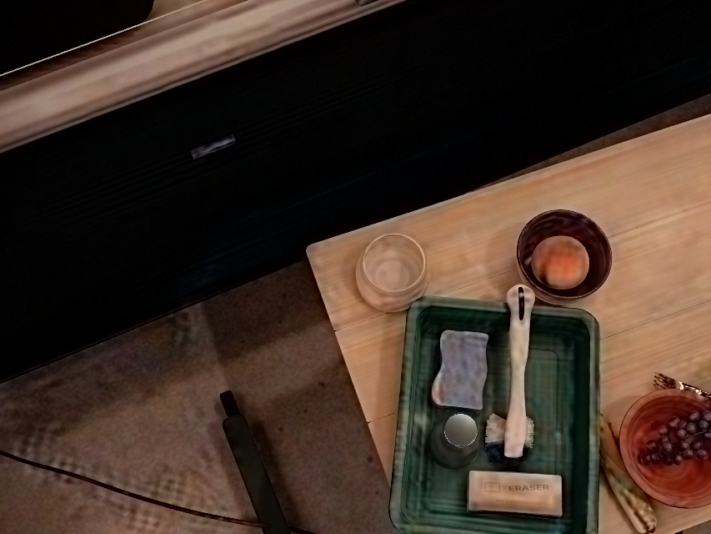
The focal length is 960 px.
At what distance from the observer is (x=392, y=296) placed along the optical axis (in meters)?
1.417

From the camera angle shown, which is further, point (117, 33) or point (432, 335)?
point (432, 335)

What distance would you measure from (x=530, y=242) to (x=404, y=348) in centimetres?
26.8

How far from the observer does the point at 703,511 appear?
4.459 feet

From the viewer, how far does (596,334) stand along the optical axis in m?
1.382

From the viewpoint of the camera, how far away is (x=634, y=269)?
4.882 feet

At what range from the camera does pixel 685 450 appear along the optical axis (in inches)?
51.83

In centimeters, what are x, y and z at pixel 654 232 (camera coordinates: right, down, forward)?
(47.1, -5.4, 151.0)

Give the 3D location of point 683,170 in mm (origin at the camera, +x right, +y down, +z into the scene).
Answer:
(530, -155, 1548)

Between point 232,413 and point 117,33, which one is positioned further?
point 232,413

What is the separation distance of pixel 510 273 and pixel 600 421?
0.863ft

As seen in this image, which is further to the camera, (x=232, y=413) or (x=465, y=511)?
(x=232, y=413)

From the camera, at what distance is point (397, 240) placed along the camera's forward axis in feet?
4.886

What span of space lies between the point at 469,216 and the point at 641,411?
399 mm

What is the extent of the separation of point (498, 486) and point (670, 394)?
0.275 metres

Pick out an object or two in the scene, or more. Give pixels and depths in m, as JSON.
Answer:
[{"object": "white cup", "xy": [391, 258], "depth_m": 1.492}, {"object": "orange peach", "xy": [555, 268], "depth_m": 1.402}, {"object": "blue grey sponge", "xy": [463, 365], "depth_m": 1.399}, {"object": "white brush", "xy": [513, 437], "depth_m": 1.348}]

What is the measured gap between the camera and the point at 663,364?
1.435 m

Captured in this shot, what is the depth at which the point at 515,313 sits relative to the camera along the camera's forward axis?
137.7 cm
